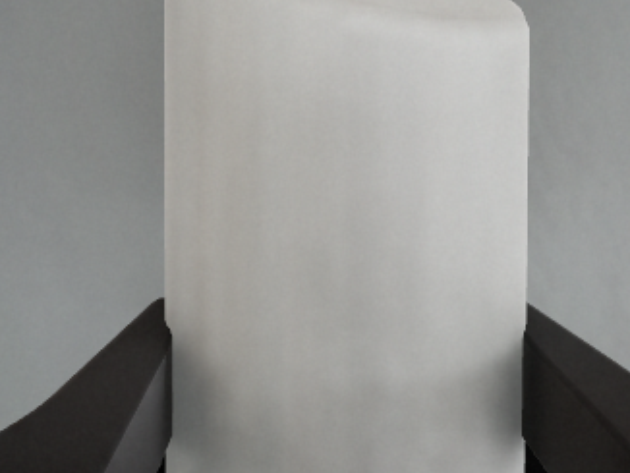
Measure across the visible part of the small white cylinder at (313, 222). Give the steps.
True span ≈ 3.2 cm
Endpoints: (164, 222), (527, 222)
Span in pixels = 527 - 164 = 363 px
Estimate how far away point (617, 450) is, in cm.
7.8
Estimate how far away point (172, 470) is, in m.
0.103
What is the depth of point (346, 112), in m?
0.091
